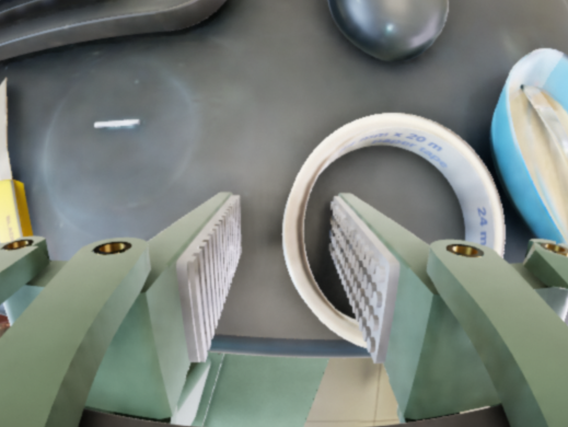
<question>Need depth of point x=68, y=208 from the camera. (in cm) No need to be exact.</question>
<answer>Around 14 centimeters</answer>
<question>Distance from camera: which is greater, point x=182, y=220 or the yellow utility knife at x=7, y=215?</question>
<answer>The yellow utility knife at x=7, y=215</answer>
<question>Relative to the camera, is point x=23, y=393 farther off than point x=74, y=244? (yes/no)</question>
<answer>No</answer>
